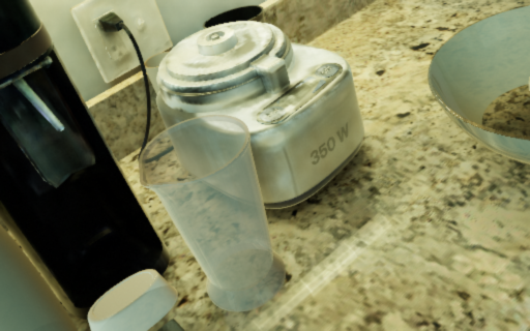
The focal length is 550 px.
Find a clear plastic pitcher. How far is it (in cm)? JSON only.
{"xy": [229, 251], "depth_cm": 51.4}
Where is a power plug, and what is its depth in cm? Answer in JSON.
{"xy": [116, 24], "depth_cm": 75.6}
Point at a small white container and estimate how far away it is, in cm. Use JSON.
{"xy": [134, 297], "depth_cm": 56.3}
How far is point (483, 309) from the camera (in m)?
0.50
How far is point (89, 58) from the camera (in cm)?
79.2
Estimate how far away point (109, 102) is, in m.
0.81
